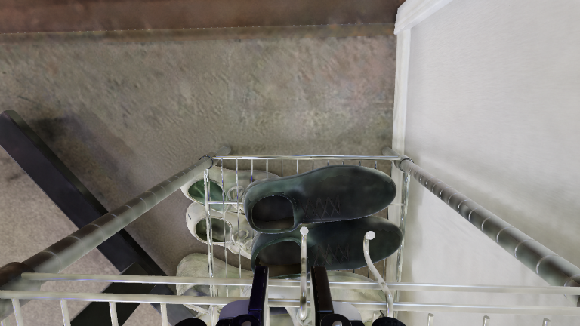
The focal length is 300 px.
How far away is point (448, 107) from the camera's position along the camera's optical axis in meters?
0.457

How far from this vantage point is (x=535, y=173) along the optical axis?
28.6 centimetres

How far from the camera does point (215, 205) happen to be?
2.384 ft

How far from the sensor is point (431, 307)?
0.166m

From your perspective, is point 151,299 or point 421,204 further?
point 421,204

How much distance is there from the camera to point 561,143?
25.6 cm

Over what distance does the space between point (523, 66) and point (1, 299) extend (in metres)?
0.456

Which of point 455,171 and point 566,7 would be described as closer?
point 566,7

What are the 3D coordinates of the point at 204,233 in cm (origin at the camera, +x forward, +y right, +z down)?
(76.8, -21.7, 17.9)

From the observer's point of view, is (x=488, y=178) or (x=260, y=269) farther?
(x=488, y=178)

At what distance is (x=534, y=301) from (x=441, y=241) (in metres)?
0.199

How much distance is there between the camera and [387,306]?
16.3 centimetres

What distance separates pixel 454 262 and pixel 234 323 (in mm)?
428

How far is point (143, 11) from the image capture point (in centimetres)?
70.0

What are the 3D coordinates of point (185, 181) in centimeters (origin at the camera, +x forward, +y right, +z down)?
(46.7, -16.1, 2.8)

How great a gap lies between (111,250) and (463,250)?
2.552 ft

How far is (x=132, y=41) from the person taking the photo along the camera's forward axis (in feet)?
2.327

